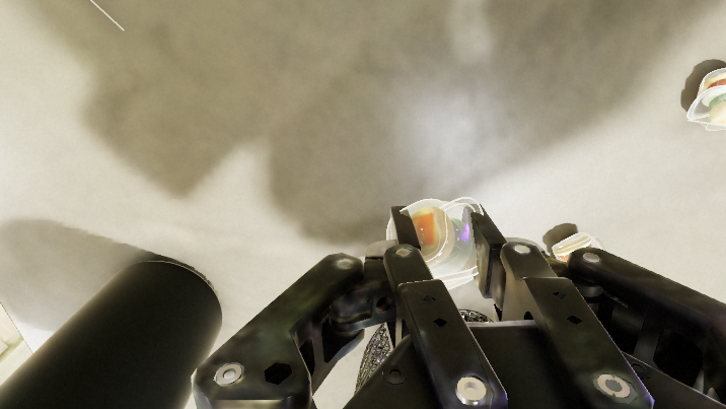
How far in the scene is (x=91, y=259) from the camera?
0.976 feet

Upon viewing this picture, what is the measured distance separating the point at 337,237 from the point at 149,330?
132 millimetres

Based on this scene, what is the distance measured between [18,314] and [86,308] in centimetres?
12.4

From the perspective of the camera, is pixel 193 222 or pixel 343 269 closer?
pixel 343 269

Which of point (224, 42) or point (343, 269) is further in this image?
point (224, 42)

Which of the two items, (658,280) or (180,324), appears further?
(180,324)

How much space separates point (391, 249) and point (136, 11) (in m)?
0.222

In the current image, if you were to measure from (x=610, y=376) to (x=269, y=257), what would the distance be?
9.96 inches

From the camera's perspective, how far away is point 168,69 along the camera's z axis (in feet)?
0.823

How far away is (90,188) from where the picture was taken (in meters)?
0.278

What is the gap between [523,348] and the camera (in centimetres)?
9.0

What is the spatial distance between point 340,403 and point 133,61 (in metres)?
0.309

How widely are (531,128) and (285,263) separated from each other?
0.649 feet

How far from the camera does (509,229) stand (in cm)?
29.6

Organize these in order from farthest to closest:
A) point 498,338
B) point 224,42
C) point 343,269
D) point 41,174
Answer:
1. point 41,174
2. point 224,42
3. point 343,269
4. point 498,338

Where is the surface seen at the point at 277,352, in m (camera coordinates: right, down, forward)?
(-0.019, 0.032, 0.087)

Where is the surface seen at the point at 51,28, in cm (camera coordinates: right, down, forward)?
(-18.7, -10.5, 24.1)

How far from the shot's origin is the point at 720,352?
86 mm

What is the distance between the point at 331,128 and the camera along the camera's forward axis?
0.266 m

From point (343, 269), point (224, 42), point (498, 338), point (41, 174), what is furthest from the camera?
point (41, 174)

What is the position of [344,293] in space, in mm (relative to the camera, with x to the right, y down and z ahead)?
(-5, 25, 114)

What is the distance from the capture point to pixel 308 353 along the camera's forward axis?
106 mm

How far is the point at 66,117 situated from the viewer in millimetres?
260
